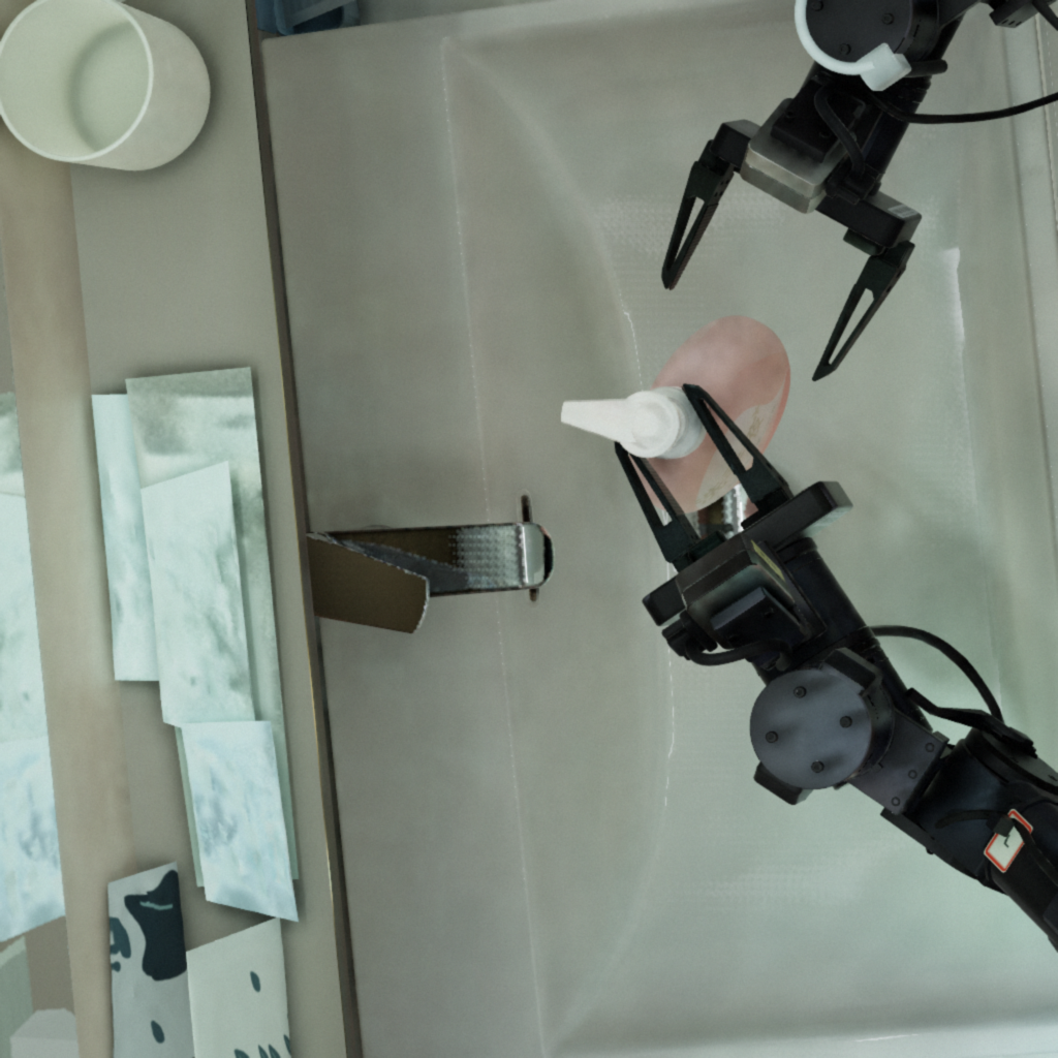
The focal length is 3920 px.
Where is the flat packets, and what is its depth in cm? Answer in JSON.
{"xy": [193, 534], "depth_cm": 190.8}
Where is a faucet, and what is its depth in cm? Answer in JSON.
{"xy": [356, 596], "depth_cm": 201.9}
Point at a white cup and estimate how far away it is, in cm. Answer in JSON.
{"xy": [69, 63], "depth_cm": 193.0}
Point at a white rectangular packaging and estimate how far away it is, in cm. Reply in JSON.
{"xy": [237, 986], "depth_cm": 187.6}
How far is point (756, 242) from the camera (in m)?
2.220
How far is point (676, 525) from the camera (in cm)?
191.8
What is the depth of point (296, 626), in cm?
192.1
